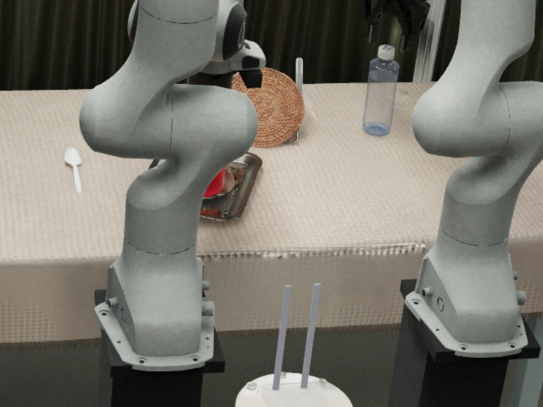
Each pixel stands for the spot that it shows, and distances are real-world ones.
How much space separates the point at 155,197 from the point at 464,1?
1.772ft

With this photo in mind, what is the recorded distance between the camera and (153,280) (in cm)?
250.0

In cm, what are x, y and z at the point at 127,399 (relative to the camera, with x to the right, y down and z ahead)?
(-22.1, 30.2, 260.1)

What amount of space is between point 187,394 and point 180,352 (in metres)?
0.14

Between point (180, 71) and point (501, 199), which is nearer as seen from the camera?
point (180, 71)

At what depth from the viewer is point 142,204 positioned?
2.46 metres

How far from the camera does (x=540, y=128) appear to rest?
2522 millimetres

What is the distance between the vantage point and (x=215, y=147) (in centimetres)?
241.5

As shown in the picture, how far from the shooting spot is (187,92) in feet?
7.92

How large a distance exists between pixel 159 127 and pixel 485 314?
0.60 m

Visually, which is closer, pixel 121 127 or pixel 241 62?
pixel 121 127

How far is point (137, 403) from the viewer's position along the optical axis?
260.8 centimetres

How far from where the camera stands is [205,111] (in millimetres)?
2401

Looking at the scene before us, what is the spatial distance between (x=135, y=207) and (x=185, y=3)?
34.9 cm

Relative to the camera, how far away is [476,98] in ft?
8.14

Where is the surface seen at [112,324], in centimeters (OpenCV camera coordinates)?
(-24.1, 18.3, 255.8)

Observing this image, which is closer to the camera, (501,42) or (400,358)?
(501,42)
